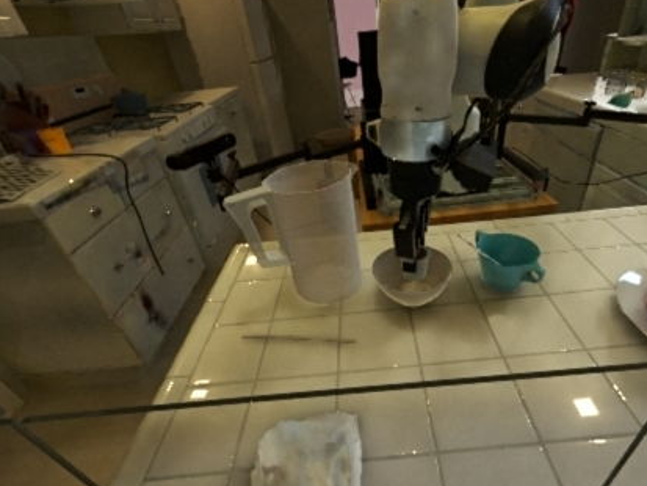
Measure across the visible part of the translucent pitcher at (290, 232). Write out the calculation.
True span ≈ 16.5 cm
Edges: (244, 235), (356, 230)
Span in pixels = √((356 − 244)² + (235 − 230)²) = 112 px
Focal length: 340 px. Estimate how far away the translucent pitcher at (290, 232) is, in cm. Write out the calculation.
Depth = focal length × true span / span in pixels = 340 × 16.5 / 112 = 50.1 cm
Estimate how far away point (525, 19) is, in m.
0.35
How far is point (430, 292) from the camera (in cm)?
49.1
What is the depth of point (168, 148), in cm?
178.0
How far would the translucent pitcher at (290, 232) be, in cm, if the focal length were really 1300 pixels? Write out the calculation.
Depth = focal length × true span / span in pixels = 1300 × 16.5 / 112 = 191.5 cm
